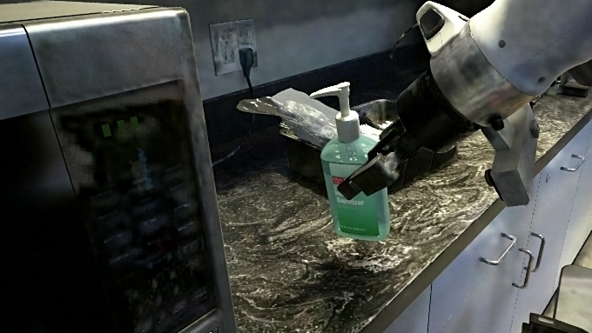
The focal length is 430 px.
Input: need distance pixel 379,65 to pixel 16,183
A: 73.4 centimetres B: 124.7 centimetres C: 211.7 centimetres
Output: B
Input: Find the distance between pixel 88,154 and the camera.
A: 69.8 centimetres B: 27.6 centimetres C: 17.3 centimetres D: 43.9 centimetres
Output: B
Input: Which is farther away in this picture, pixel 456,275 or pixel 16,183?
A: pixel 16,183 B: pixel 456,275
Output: B
